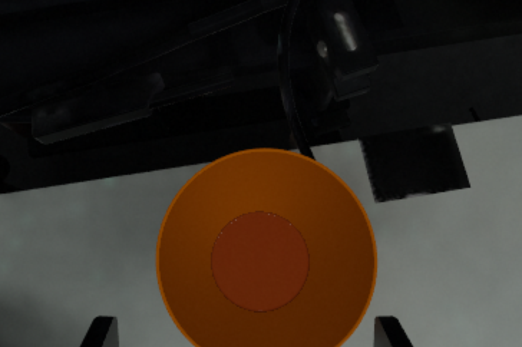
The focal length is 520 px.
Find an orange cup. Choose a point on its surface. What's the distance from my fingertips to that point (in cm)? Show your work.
Where the fingertips would meet: at (245, 320), depth: about 18.5 cm
Orange cup: at (222, 247), depth: about 25.8 cm
Ahead = object depth - fingertip depth = 25.8 - 18.5 = 7.3 cm
Right of the fingertips: about -1.0 cm
Down from the fingertips: about -1.3 cm
Total distance = sqrt(ahead^2 + right^2 + down^2) = sqrt(7.3^2 + (-1.0)^2 + (-1.3)^2) = 7.5 cm
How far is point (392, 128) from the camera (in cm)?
107.9
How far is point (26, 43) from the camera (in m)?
0.260
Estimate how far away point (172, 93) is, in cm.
23.7
